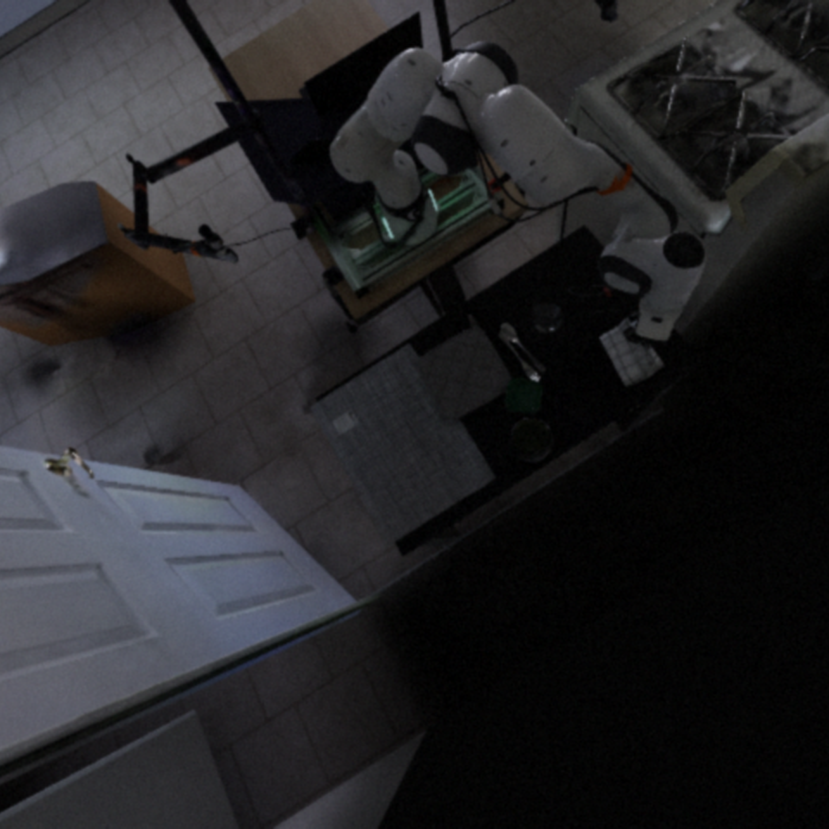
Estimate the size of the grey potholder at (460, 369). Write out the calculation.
Actual size ~ 20.9 cm
Opposite edges: (428, 389), (494, 349)
Size in pixels = sqrt((494 - 428)**2 + (389 - 349)**2) = 77 px
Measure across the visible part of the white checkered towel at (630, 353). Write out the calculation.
Actual size ~ 15.0 cm
Opposite edges: (614, 328), (646, 378)
Size in pixels = sqrt((646 - 614)**2 + (378 - 328)**2) = 59 px
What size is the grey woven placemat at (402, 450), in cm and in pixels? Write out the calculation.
Actual size ~ 44.6 cm
Opposite edges: (355, 376), (441, 512)
Size in pixels = sqrt((441 - 355)**2 + (512 - 376)**2) = 161 px
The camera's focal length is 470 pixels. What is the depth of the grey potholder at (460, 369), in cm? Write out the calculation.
Depth = focal length * actual size / size in pixels = 470 * 20.9 / 77 = 127.6 cm
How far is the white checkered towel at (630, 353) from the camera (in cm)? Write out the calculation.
Depth = focal length * actual size / size in pixels = 470 * 15.0 / 59 = 119.5 cm
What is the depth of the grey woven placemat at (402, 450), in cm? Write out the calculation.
Depth = focal length * actual size / size in pixels = 470 * 44.6 / 161 = 130.2 cm
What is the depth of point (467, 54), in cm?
76.0
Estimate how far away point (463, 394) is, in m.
1.24
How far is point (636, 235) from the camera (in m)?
0.85
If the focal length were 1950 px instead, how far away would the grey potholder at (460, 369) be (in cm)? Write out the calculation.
Depth = focal length * actual size / size in pixels = 1950 * 20.9 / 77 = 529.3 cm
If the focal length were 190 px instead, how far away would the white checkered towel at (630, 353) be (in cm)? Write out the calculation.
Depth = focal length * actual size / size in pixels = 190 * 15.0 / 59 = 48.3 cm
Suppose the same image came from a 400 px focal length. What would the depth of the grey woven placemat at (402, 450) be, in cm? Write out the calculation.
Depth = focal length * actual size / size in pixels = 400 * 44.6 / 161 = 110.8 cm
